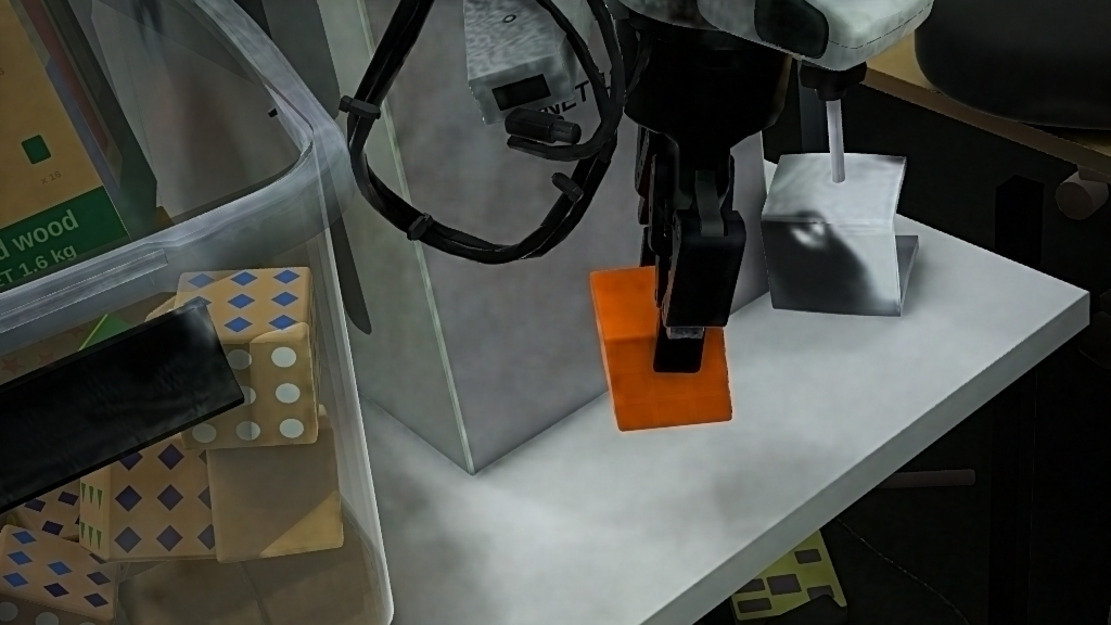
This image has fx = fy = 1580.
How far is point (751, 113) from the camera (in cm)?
65.0
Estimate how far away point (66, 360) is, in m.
0.587
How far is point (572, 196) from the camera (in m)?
0.602
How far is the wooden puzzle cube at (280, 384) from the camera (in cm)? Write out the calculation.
True size ≈ 2.6 cm
Endpoints: (250, 385), (314, 383)
Apparent size = √((314 - 250)² + (385 - 383)²) = 64 px
Distance = focal length × true size / apparent size = 1580 × 2.6 / 64 = 64.2 cm
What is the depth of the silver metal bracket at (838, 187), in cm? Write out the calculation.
True size ≈ 7.6 cm
Endpoints: (770, 186), (900, 189)
Apparent size = √((900 - 770)² + (189 - 186)²) = 130 px
Distance = focal length × true size / apparent size = 1580 × 7.6 / 130 = 92.4 cm
